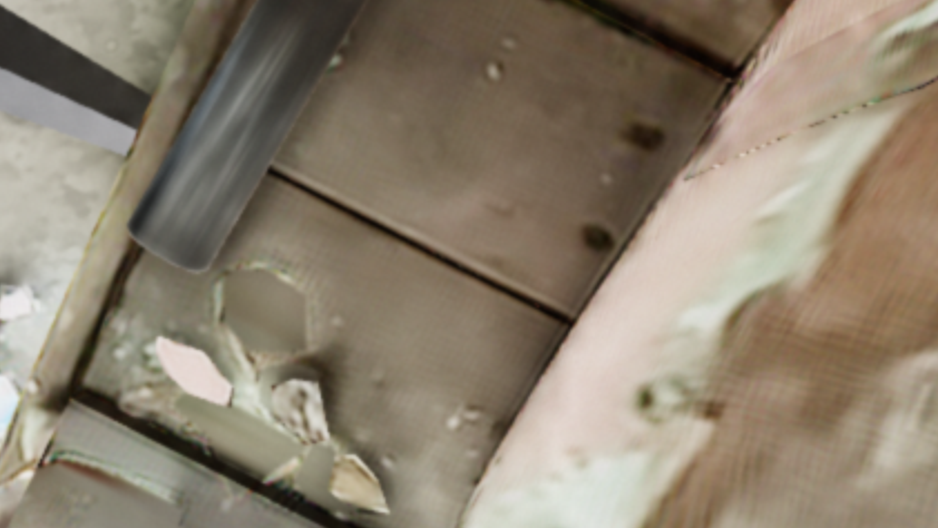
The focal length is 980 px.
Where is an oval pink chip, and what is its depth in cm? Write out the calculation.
Position in the image: (197, 375)
Endpoints: (159, 336), (230, 407)
Span in the image = √((230 − 159)² + (407 − 336)²) = 100 px
True span ≈ 3.2 cm
Distance = focal length × true span ÷ span in the image = 980 × 3.2 ÷ 100 = 31.4 cm
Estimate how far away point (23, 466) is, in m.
0.343
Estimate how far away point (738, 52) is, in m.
0.306
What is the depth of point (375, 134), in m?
0.311
